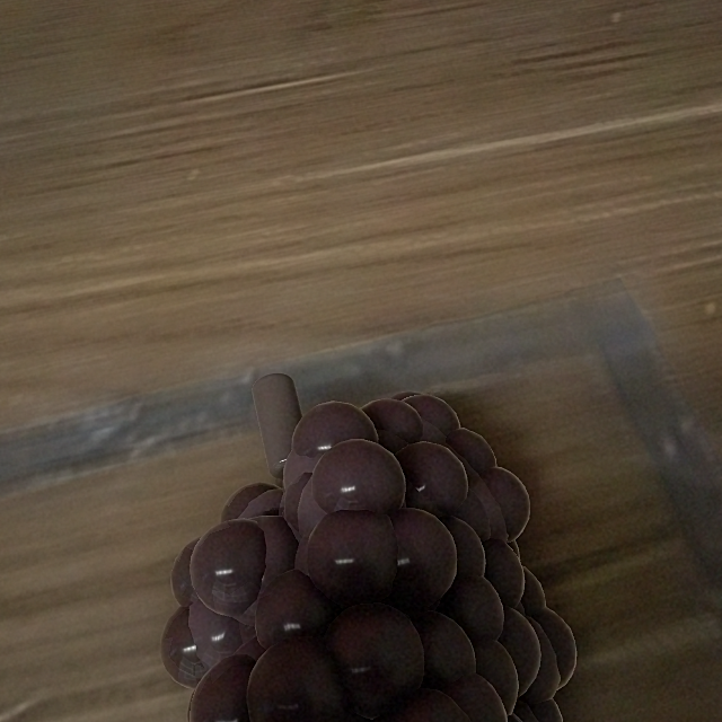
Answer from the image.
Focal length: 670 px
> Is it more than 6 cm from the camera to point (192, 670)? Write 1 for yes and 0 for no.
1
> Find how much deeper point (571, 126) is than point (565, 601) in this image. Give it in centimeters. A rough figure will do.
8 cm.
> How far are point (388, 239) and point (571, 126) from each other in centimeters? A rough figure will do.
9 cm.
> Does point (719, 621) lie farther from the camera than point (388, 239)? Write 1 for yes and 0 for no.
0
> distance from camera to point (566, 583) in centimeters? A rough figure will do.
18 cm.
> Estimate, in the real 3D scene, the distance from point (565, 601) to point (719, 621). Give it in centimeters. A rough figure will do.
4 cm.
